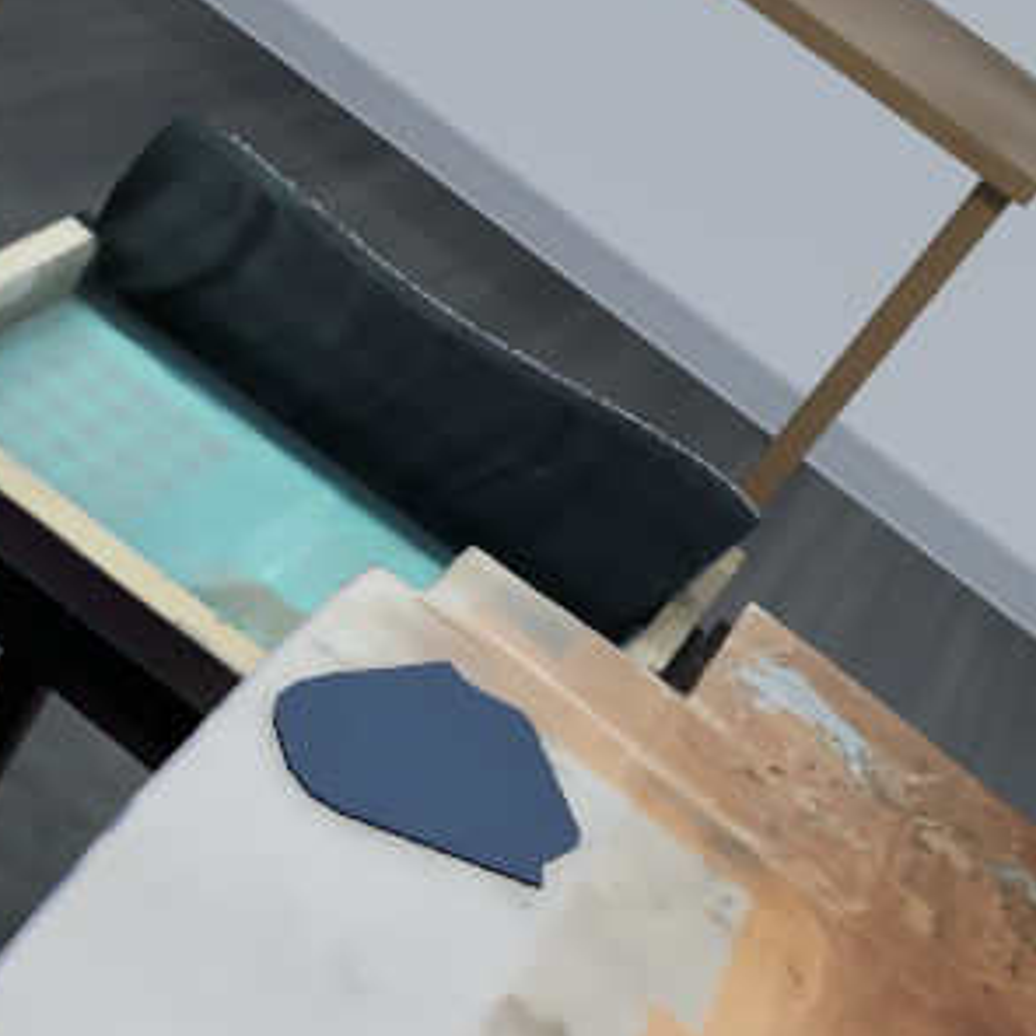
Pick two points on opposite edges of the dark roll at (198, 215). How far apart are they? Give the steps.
Physical size ≈ 13.3 cm
Edge pixels: (127, 303), (251, 151)
Size in pixels = √((251 − 127)² + (303 − 151)²) = 196 px
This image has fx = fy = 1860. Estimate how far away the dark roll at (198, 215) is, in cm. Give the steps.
Depth = focal length × physical size ÷ size in pixels = 1860 × 13.3 ÷ 196 = 126.2 cm
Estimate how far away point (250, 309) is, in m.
1.213
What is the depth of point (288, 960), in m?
0.583
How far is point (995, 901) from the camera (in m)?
0.829
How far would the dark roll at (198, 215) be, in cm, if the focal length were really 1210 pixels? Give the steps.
Depth = focal length × physical size ÷ size in pixels = 1210 × 13.3 ÷ 196 = 82.1 cm
